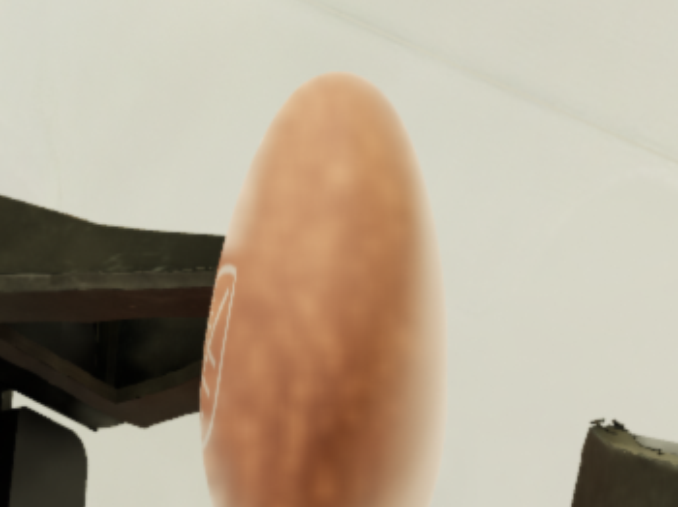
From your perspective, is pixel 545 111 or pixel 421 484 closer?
pixel 421 484

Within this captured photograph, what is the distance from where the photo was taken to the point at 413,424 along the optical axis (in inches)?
4.10

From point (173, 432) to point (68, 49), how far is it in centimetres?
18.5

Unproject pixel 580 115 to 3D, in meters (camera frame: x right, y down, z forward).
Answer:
(0.064, -0.037, 0.333)

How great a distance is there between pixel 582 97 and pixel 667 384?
8.7 centimetres

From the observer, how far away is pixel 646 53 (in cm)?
33.0

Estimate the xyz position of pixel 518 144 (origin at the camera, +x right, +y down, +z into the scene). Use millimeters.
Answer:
(49, -30, 341)

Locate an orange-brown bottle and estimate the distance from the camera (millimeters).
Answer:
(328, 469), 100 millimeters

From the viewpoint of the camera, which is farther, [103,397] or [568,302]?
[568,302]

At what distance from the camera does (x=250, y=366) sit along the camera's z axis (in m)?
0.102

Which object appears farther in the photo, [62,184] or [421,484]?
[62,184]

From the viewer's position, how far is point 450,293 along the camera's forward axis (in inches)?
13.09

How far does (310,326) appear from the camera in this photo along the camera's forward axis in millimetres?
94

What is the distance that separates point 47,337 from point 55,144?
0.930ft

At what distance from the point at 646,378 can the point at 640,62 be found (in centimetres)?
8.8

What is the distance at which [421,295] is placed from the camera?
0.327 ft

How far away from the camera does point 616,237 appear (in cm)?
31.2

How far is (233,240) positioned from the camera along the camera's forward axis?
0.360ft
